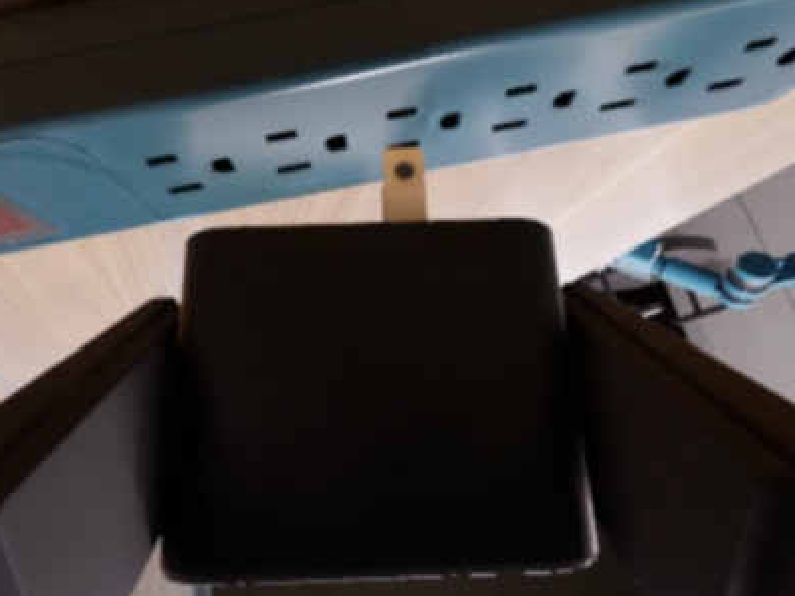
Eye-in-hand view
Exercise: find the lateral displacement from the fingertips to the blue-teal power strip at [118, 108]. 5.0 centimeters left
End effector frame, image vertical: up or down toward the blue-teal power strip at [118, 108]? Up
I want to know how far the blue-teal power strip at [118, 108] is from the camera. 9.2 centimeters
